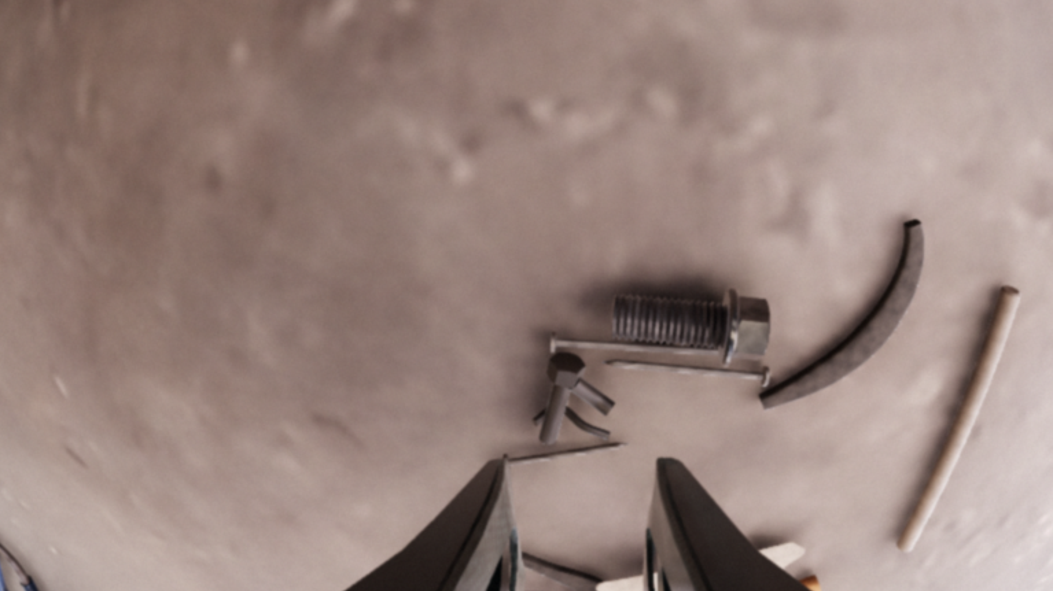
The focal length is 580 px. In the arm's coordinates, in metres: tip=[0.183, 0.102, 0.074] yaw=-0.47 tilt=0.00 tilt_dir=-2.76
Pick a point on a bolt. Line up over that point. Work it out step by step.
Bolt: pixel (677, 324)
Going straight down, the gripper lands at: (580, 407)
Error right in the image ≈ 0.016 m
Error up in the image ≈ 0.025 m
Image right, in the arm's axes = (cos(yaw), sin(yaw)) = (cos(-0.47), sin(-0.47)) = (0.892, -0.453)
Image up, in the arm's axes = (-sin(yaw), cos(yaw)) = (0.453, 0.892)
Move = error right × image right + error up × image up = 0.016 × (0.892, -0.453) + 0.025 × (0.453, 0.892) = (0.026, 0.015) m
New position = tip + move = (0.183, 0.102) + (0.026, 0.015) = (0.209, 0.117) m
Distance to move = √(0.026² + 0.015²) = 0.030 m
Lined up before the move (within 0.02 m)? 0.030 ≥ 0.02, so no
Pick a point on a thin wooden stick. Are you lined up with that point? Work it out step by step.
Thin wooden stick: pixel (927, 505)
Going straight down, the gripper lands at: (580, 407)
Error right in the image ≈ 0.092 m
Error up in the image ≈ -0.033 m
Image right, in the arm's axes = (cos(yaw), sin(yaw)) = (cos(-0.47), sin(-0.47)) = (0.892, -0.453)
Image up, in the arm's axes = (-sin(yaw), cos(yaw)) = (0.453, 0.892)
Move = error right × image right + error up × image up = 0.092 × (0.892, -0.453) + (-0.033) × (0.453, 0.892) = (0.067, -0.071) m
New position = tip + move = (0.183, 0.102) + (0.067, -0.071) = (0.250, 0.031) m
Distance to move = √(0.067² + (-0.071)²) = 0.098 m
Lined up (within 0.02 m)? 0.098 ≥ 0.02, so no
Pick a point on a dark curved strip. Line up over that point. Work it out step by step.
Dark curved strip: pixel (905, 288)
Going straight down, the gripper lands at: (580, 407)
Error right in the image ≈ 0.065 m
Error up in the image ≈ 0.029 m
Image right, in the arm's axes = (cos(yaw), sin(yaw)) = (cos(-0.47), sin(-0.47)) = (0.892, -0.453)
Image up, in the arm's axes = (-sin(yaw), cos(yaw)) = (0.453, 0.892)
Move = error right × image right + error up × image up = 0.065 × (0.892, -0.453) + 0.029 × (0.453, 0.892) = (0.071, -0.004) m
New position = tip + move = (0.183, 0.102) + (0.071, -0.004) = (0.254, 0.098) m
Distance to move = √(0.071² + (-0.004)²) = 0.071 m
Lined up before the move (within 0.02 m)? 0.071 ≥ 0.02, so no
